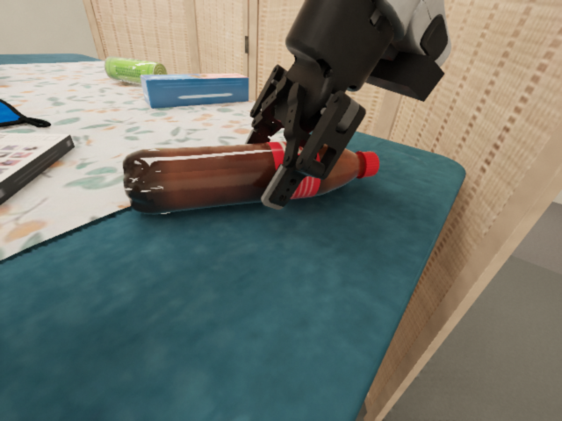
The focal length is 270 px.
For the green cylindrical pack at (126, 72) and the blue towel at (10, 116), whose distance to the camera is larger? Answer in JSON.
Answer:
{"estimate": "green cylindrical pack"}
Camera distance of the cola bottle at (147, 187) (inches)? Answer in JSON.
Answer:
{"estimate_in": 8.3}
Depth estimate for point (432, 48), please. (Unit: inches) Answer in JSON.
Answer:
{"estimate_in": 8.5}
